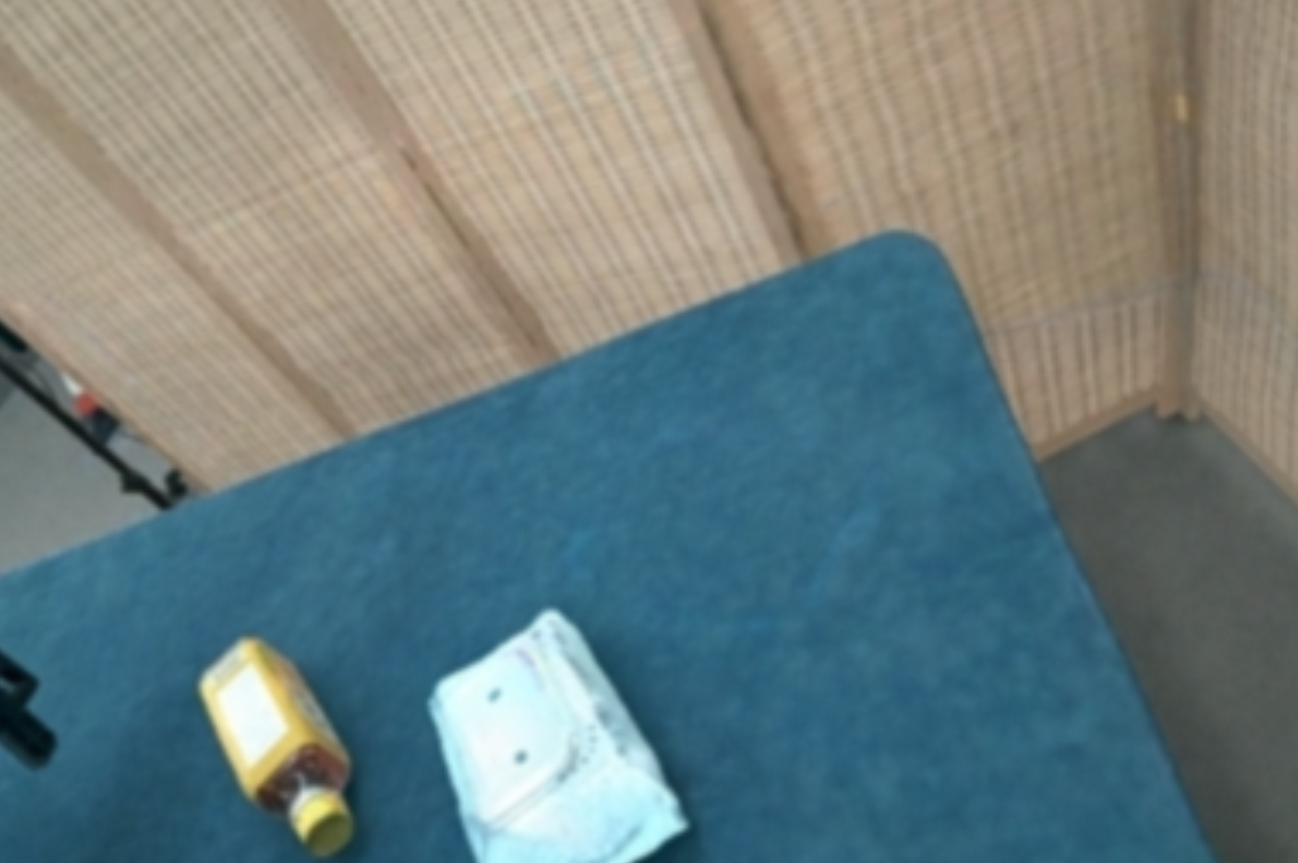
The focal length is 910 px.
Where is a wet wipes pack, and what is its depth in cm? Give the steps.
Location: (546, 789)
Edges: (465, 825), (633, 721)
Span in pixels = sqrt((633 - 465)**2 + (825 - 721)**2) = 198 px
Actual span ~ 10.8 cm
Depth = focal length * actual span / span in pixels = 910 * 10.8 / 198 = 49.6 cm
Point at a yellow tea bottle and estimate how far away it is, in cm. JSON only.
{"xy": [255, 720], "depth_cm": 64.3}
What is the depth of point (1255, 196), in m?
1.078
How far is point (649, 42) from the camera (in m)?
1.031
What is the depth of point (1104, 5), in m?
1.075
